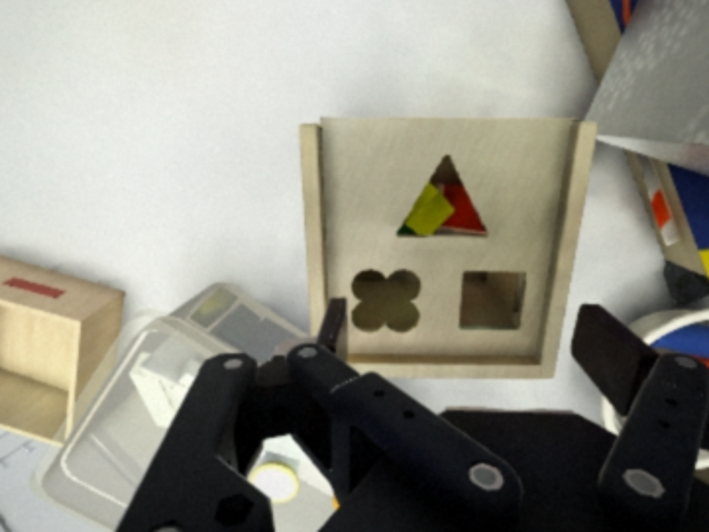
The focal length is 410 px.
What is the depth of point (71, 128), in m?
0.336
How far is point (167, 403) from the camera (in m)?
0.270
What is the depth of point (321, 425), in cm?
11.3
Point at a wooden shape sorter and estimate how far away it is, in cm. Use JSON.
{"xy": [507, 289], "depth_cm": 29.6}
